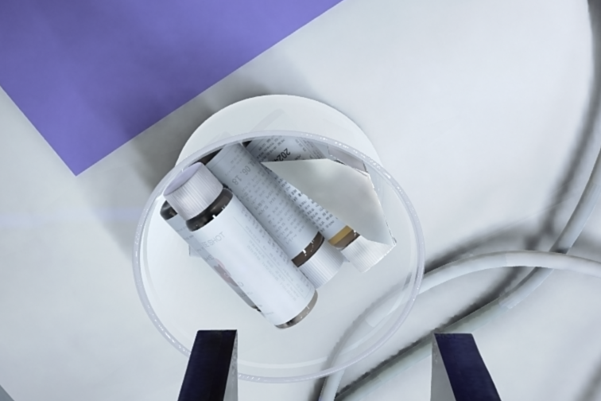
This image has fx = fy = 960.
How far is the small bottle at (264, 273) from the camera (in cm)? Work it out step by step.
Real size: about 6.3 cm
Opposite edges: (207, 207), (303, 318)
Apparent size = sqrt((303 - 207)^2 + (318 - 207)^2) = 147 px
Depth = focal length * real size / apparent size = 960 * 6.3 / 147 = 41.1 cm
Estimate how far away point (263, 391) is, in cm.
50.4
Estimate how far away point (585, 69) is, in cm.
43.3
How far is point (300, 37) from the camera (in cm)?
42.3
